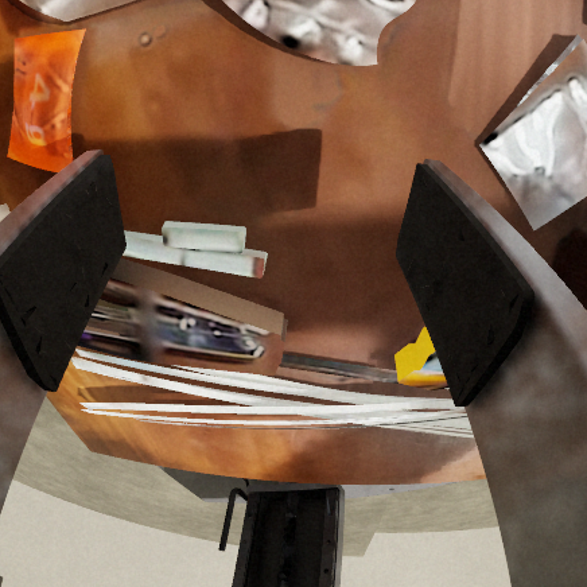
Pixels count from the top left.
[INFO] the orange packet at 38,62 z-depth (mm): 82
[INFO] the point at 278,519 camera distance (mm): 491
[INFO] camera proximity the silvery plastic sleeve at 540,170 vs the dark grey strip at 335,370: silvery plastic sleeve
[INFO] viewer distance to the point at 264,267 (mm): 132
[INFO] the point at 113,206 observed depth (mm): 72
